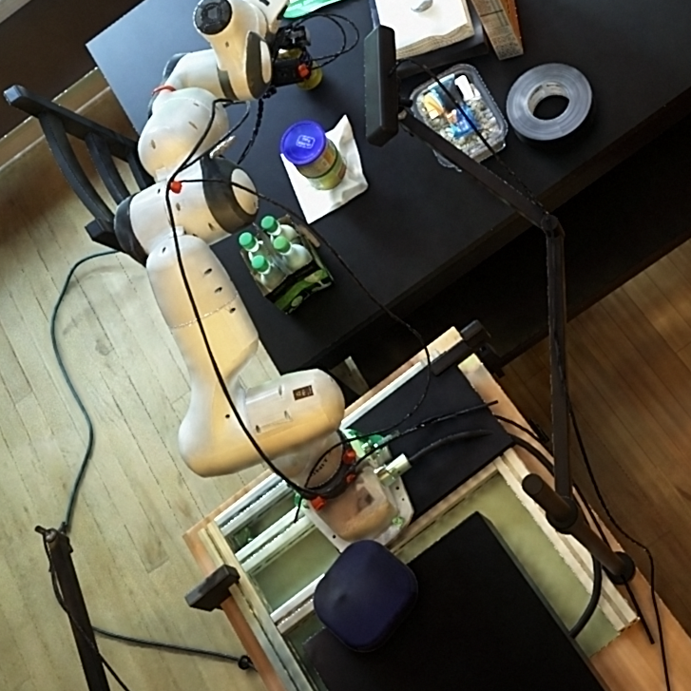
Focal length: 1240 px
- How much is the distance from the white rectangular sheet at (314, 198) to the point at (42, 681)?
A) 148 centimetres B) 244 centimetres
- A)
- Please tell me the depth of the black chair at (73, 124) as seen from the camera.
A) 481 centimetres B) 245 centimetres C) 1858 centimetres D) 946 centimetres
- B)
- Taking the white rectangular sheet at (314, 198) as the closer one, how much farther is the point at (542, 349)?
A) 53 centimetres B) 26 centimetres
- A)
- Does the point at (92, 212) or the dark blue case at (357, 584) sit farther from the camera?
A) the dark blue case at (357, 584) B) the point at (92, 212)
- B)
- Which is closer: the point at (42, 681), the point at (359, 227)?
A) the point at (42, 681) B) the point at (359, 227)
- B)
